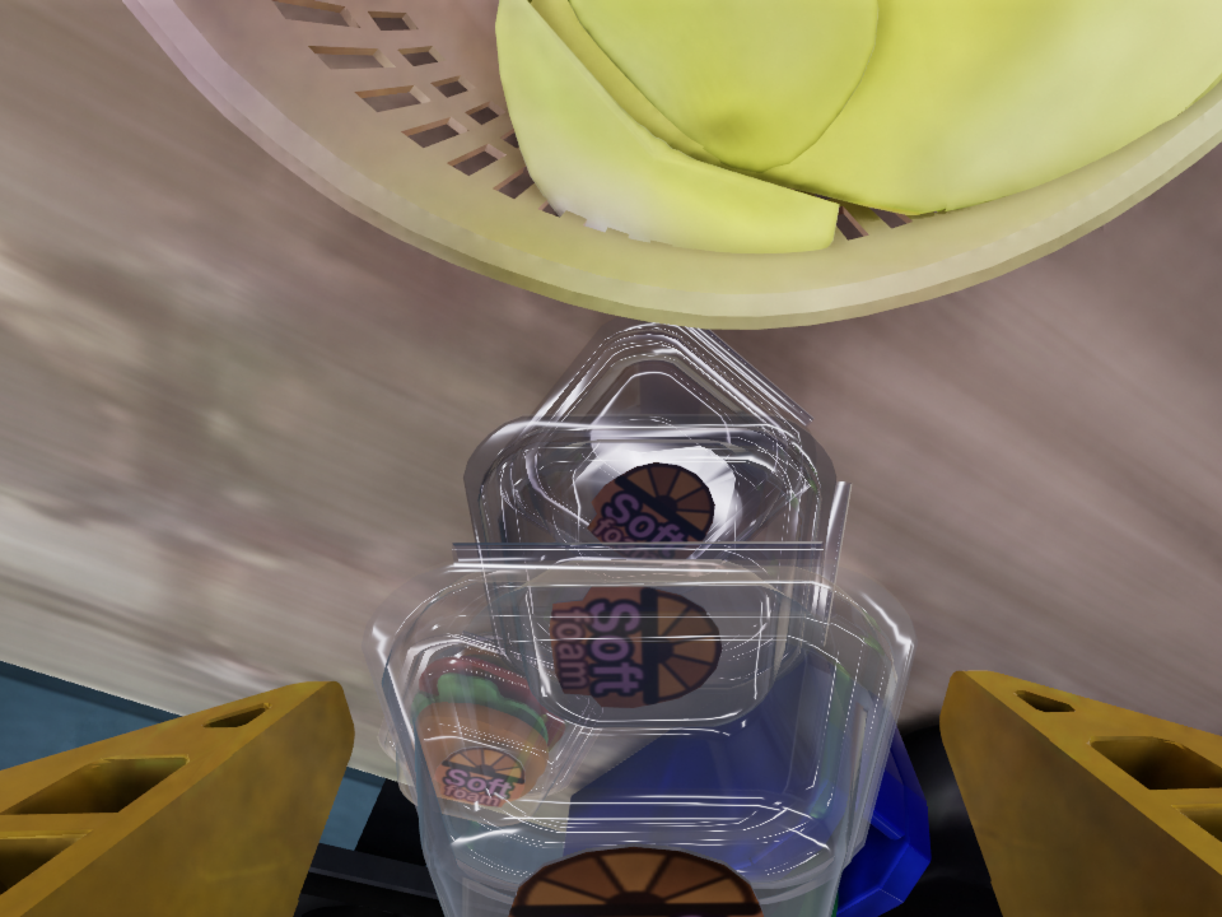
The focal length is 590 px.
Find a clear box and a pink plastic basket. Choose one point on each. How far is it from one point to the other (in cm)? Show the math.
Clear box: at (782, 703), depth ≈ 7.3 cm
Pink plastic basket: at (241, 64), depth ≈ 8.7 cm
Difference across the image ≈ 11.7 cm
Depth difference = 8.7 − 7.3 = 1.4 cm
Straight-line distance = √(difference across the image² + depth difference²) = √(11.7² + 1.4²) = 11.8 cm
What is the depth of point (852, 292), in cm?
10.5
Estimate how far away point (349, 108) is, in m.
0.099
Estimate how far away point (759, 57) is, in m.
0.112
